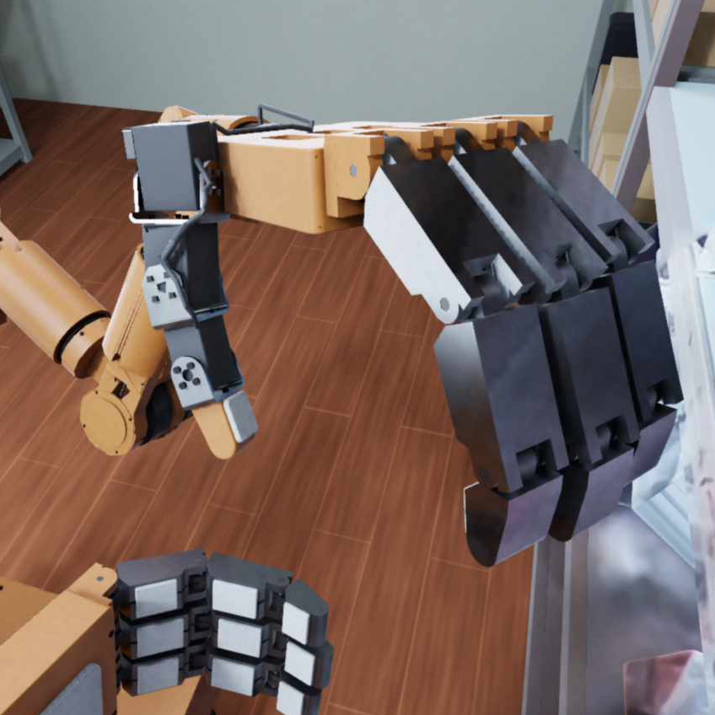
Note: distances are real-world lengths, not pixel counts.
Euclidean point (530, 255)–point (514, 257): 0.3 inches
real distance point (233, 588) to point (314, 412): 61.1 inches
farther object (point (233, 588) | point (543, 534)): point (233, 588)
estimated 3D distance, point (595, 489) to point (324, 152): 6.9 inches
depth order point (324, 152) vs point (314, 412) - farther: point (314, 412)
